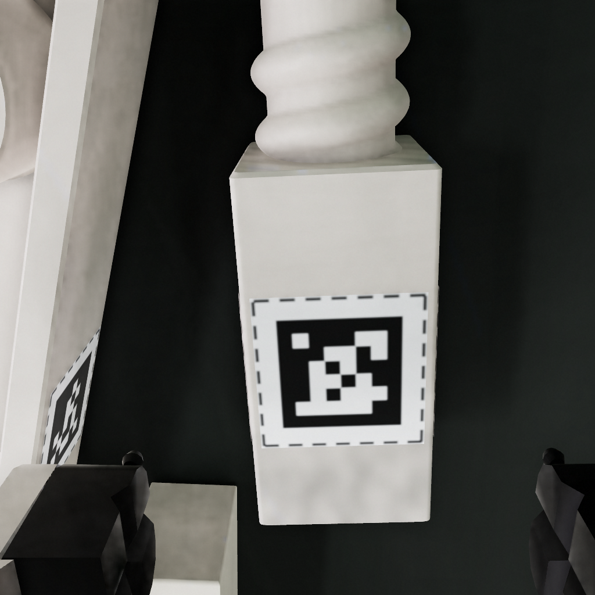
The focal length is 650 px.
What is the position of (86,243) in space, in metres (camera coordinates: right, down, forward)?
(-0.034, -0.009, 0.105)

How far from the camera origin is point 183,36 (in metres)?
0.113

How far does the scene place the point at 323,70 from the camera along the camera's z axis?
0.089 m

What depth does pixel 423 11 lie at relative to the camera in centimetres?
11.1

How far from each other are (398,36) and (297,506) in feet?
0.253

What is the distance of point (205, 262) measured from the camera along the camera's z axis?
12.9 cm

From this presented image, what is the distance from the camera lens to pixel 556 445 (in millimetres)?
143

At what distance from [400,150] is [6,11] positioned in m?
0.061

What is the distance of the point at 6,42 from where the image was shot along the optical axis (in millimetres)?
89

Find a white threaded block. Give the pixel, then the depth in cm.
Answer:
(328, 130), 9.2 cm

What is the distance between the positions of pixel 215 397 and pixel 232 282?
0.027m

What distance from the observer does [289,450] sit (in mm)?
108

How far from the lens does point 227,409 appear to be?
0.141 meters

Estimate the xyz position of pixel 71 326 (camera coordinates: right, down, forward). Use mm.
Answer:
(-38, 5, 110)

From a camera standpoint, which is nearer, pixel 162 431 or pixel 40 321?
pixel 40 321

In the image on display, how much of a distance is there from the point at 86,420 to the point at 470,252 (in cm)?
8.9

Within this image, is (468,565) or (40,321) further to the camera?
(468,565)

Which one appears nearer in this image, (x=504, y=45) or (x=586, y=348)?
(x=504, y=45)
